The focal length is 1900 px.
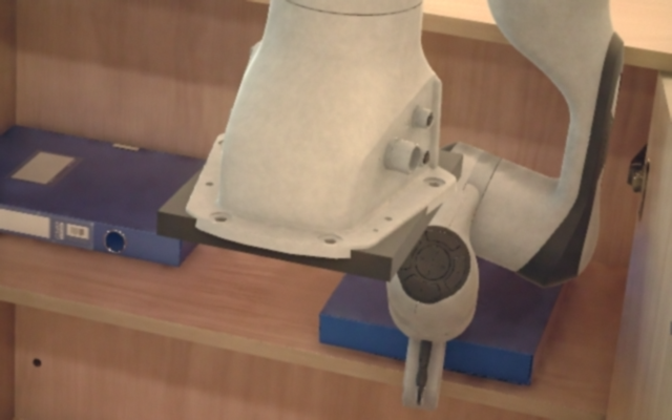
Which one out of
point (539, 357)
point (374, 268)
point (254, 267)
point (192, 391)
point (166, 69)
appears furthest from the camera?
point (192, 391)

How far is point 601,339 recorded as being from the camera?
6.970 ft

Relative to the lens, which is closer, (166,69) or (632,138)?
(632,138)

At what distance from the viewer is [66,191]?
2.290 m

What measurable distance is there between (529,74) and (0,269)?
2.156 ft

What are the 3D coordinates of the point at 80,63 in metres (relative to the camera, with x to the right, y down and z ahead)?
(-0.325, -0.186, 2.421)

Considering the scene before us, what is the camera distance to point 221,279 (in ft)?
7.189

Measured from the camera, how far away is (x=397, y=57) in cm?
134.3

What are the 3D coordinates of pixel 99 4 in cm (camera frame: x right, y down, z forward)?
(-29.6, -25.7, 238.1)

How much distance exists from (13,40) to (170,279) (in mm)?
444

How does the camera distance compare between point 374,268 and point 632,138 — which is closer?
point 374,268

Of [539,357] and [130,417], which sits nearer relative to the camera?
[539,357]

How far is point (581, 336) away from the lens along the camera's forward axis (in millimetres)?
2128

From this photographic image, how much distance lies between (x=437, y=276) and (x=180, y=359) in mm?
873

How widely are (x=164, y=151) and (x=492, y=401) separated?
2.096ft

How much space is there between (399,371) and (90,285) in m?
0.379

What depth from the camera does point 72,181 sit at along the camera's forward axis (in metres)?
2.319

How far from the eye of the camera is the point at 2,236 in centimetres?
225.3

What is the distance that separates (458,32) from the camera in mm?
1827

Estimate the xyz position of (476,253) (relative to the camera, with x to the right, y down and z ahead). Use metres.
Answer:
(0.134, 0.042, 1.817)

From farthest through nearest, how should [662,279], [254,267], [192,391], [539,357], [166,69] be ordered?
[192,391], [166,69], [254,267], [539,357], [662,279]

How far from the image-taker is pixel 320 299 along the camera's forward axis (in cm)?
216.3
